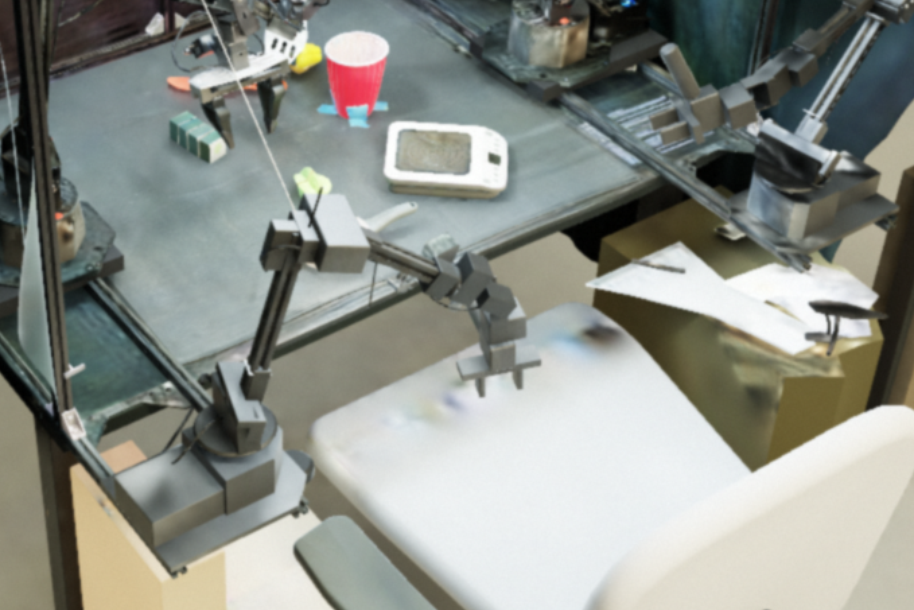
Operator: Tell me how wide the white stove is. (Unit: centimeters) Format: JSON
Robot: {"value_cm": 18}
Operator: Could you tell me how far apart the white stove at 455,152 and the papers at 788,283 really are? (Unit: centimeters) Format: JSON
Robot: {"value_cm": 54}
Operator: From where this photo was taken, how far away is the papers? (Unit: centimeters) Format: JSON
Robot: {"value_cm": 268}
